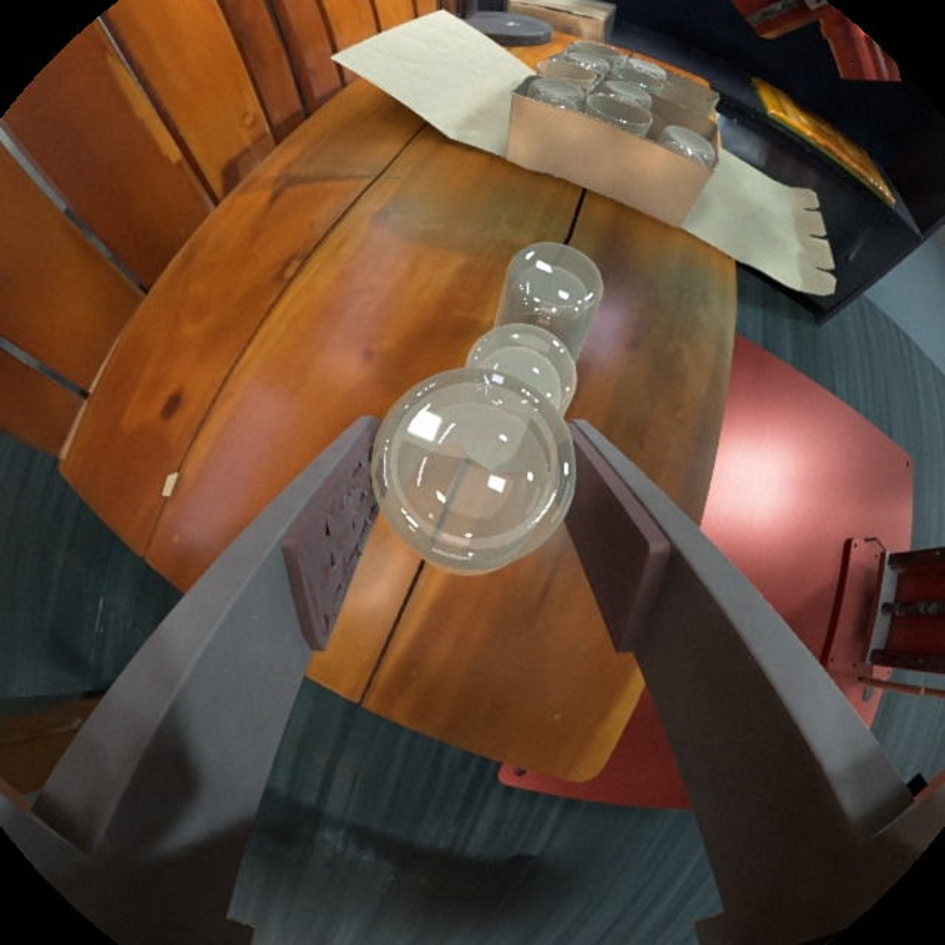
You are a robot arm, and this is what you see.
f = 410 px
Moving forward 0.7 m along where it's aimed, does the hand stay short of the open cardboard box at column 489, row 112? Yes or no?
No.
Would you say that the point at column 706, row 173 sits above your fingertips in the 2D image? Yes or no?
Yes.
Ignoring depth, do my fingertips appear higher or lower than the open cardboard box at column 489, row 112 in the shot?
Lower.
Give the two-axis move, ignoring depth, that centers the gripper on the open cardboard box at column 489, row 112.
0.018 m right, 0.232 m up.
